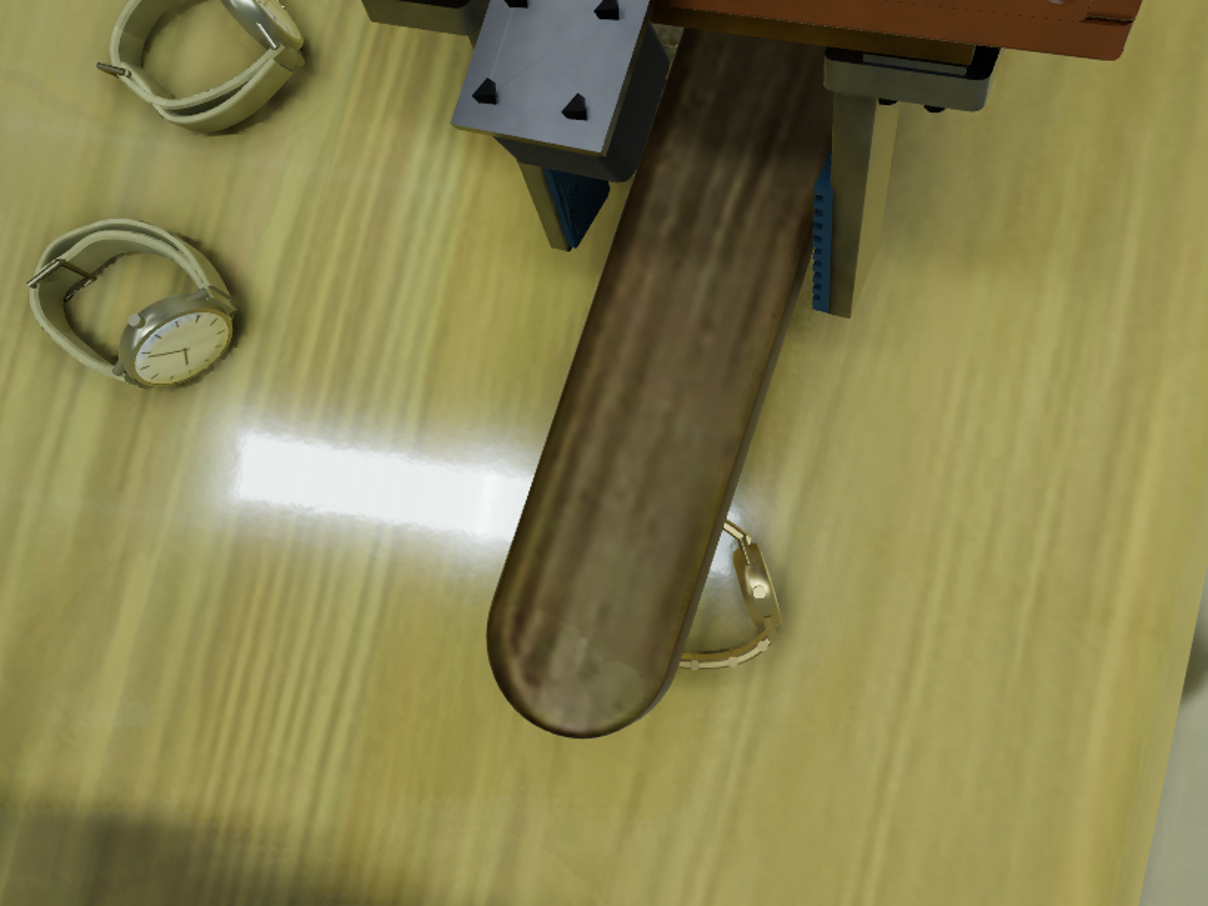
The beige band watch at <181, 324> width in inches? 2.5
